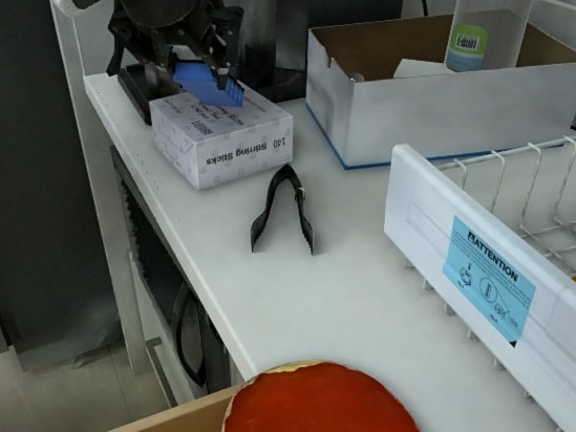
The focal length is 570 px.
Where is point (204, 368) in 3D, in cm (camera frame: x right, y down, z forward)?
(-12.6, 22.9, 83.2)

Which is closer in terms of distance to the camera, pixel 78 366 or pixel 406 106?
pixel 406 106

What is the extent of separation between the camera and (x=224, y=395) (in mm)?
546

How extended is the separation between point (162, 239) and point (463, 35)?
0.50 meters

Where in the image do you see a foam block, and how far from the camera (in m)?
(197,70), 0.614 m

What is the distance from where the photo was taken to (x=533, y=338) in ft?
1.36

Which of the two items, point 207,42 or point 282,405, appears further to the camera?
point 207,42

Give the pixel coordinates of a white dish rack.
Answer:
(541,324)

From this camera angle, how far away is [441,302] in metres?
0.56

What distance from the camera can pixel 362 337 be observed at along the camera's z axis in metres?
0.52

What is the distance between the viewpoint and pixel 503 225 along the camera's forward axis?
436 mm

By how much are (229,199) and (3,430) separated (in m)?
1.09

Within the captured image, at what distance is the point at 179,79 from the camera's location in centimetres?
61.8

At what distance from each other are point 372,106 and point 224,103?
183mm

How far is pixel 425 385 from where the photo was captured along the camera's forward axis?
1.554 ft

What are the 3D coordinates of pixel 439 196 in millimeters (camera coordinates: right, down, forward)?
(126, -16, 487)

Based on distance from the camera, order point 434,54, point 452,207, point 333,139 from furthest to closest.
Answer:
point 434,54 > point 333,139 > point 452,207

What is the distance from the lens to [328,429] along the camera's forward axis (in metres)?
0.42

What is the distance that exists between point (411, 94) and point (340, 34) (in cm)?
20.7

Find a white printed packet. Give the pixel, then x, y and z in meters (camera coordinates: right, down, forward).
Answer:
(205, 142), at (-0.100, -0.089, 0.683)
